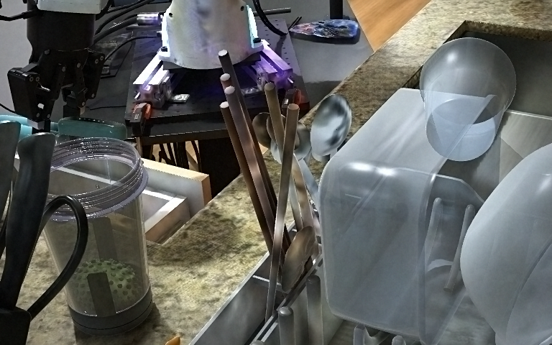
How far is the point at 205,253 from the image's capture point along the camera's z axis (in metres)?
0.803

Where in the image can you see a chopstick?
[291, 130]

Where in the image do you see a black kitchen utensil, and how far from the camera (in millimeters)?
(23, 231), 485 millimeters

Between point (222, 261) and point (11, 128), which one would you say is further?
point (222, 261)

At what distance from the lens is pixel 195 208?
1037 mm

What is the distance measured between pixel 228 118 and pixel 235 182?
16.72 inches

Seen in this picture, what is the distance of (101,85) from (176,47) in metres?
0.186

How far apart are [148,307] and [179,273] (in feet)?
0.218

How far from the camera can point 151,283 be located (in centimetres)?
76.7

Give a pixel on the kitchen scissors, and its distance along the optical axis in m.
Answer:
(34, 308), 0.524 m

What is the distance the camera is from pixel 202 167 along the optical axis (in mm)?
1402

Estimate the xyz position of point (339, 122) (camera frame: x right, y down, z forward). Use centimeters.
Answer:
(4.6, -3.6, 57.4)

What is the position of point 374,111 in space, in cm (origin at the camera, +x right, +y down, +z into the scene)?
(13.0, -8.2, 105.0)

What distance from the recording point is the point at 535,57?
1285 millimetres

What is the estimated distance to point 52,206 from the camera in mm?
528

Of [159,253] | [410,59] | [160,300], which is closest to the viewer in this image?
[160,300]

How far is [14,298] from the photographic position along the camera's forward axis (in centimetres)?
48.9

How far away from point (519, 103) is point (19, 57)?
194.9 centimetres

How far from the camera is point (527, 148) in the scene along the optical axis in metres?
1.250

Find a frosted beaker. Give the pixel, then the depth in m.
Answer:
(466, 80), 0.540 m

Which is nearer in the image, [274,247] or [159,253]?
[274,247]

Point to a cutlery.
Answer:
[336, 108]

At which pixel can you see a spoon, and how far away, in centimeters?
[295,258], 56.8 centimeters
